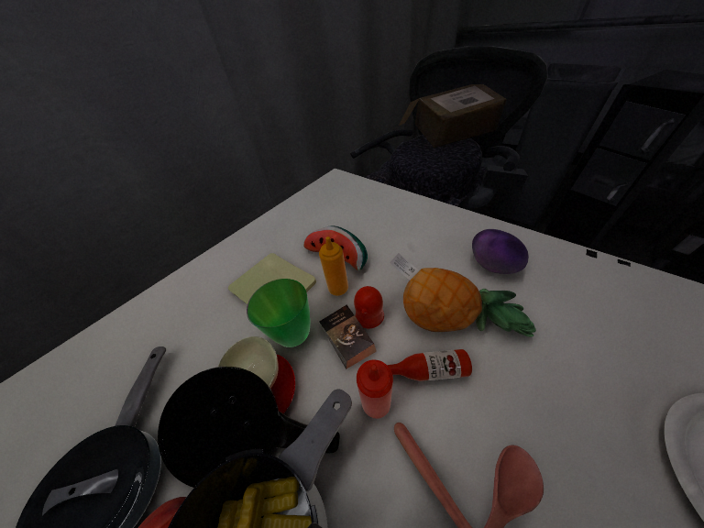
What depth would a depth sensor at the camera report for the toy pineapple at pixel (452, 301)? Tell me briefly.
309 mm.
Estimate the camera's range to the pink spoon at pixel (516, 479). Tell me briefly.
194 mm from the camera.
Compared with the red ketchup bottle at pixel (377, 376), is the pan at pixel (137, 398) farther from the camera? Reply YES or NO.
YES
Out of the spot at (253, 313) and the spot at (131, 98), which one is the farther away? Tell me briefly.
It's the spot at (131, 98).
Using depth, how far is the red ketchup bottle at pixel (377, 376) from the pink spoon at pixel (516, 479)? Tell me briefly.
129 mm or so.
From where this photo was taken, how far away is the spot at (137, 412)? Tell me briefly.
That's 300 mm.
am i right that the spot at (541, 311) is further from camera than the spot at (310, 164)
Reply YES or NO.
NO
